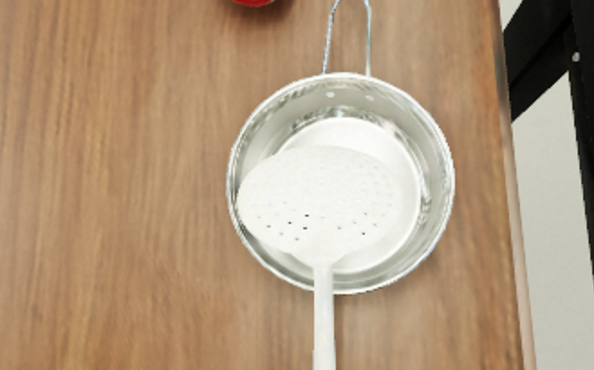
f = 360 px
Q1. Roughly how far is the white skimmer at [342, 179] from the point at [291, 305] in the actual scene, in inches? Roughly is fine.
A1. ~3 in

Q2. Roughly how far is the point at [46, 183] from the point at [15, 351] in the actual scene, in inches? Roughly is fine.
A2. ~3 in

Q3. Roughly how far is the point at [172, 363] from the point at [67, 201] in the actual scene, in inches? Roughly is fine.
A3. ~4 in

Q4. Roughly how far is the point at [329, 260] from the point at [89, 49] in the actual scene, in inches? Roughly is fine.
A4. ~7 in

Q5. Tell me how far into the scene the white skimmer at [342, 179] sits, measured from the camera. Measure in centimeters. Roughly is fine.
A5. Roughly 13 cm.

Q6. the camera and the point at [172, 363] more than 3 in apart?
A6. Yep

